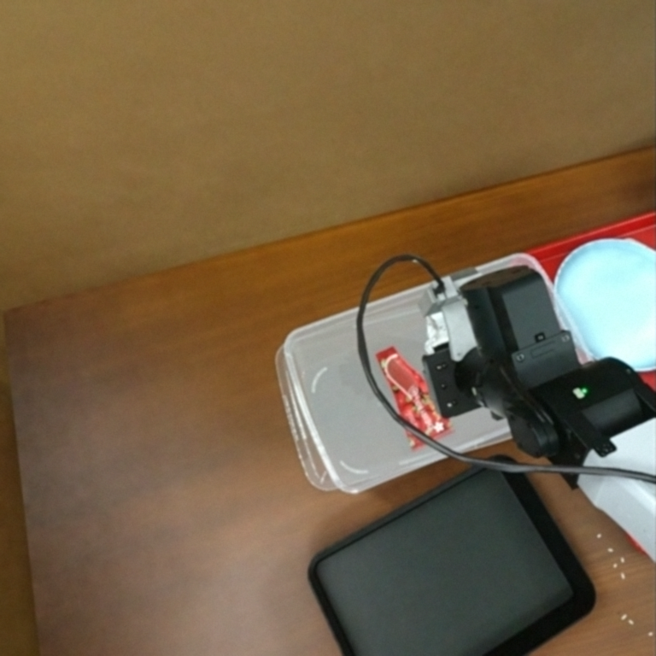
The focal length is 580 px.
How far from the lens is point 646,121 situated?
2.674 feet

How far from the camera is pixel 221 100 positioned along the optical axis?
0.54 m

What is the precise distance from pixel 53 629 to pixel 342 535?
1.065 feet

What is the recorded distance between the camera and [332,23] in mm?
499

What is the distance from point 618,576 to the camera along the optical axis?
0.66 meters

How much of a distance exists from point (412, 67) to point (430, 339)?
0.914 feet

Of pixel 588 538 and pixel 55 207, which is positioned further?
pixel 588 538

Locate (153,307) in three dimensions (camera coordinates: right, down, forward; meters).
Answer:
(-0.228, -0.026, 0.755)

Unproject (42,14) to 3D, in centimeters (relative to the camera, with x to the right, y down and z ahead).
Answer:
(-20.5, -22.5, 41.5)

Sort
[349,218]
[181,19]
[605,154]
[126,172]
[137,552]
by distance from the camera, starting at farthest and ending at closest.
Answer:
[605,154] → [349,218] → [137,552] → [126,172] → [181,19]

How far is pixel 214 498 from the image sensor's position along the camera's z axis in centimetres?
67.4

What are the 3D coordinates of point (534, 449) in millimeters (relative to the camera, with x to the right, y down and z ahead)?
(140, 83, 393)

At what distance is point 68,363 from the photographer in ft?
2.38

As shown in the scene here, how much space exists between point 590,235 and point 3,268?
2.457ft

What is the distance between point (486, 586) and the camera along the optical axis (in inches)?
25.48

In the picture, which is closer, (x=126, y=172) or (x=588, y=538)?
(x=126, y=172)

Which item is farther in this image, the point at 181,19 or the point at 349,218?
the point at 349,218

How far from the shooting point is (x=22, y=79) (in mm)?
456

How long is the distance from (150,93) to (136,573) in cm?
50.0

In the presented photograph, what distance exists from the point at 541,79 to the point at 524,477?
0.45 metres

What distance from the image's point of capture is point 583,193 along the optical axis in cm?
84.3

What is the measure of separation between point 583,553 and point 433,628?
196mm

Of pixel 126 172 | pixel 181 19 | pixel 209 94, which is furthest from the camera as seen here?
pixel 126 172
